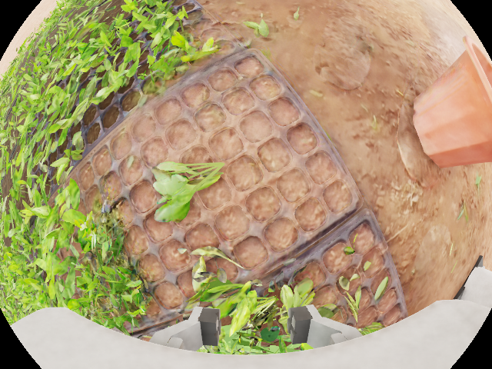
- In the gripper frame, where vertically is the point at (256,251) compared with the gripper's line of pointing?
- 1.0 cm up
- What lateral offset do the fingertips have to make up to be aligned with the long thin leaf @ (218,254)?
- 3.7 cm left
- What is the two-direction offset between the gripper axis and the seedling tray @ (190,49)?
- 8.2 cm left; 27.4 cm up
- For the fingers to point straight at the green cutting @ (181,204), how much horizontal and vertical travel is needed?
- 7.8 cm left; 6.6 cm up
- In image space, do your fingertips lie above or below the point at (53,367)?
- above
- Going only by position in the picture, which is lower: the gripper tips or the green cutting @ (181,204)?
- the gripper tips
